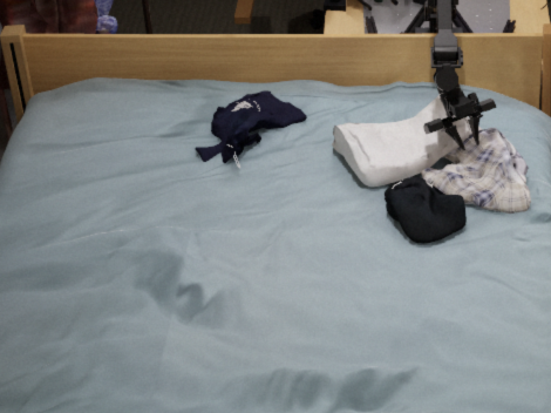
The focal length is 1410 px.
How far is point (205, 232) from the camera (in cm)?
348.7
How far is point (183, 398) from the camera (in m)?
3.012
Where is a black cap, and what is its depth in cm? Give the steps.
Position in the image: (427, 222)
Edges: (397, 221), (451, 194)
Apparent size = sqrt((451 - 397)**2 + (221 - 194)**2) = 60 px
Actual size ~ 15.0 cm
Depth = focal length * actual size / apparent size = 1410 * 15.0 / 60 = 352.5 cm
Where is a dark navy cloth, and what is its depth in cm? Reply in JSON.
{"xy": [281, 115], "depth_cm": 384.8}
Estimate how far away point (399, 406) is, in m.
2.965
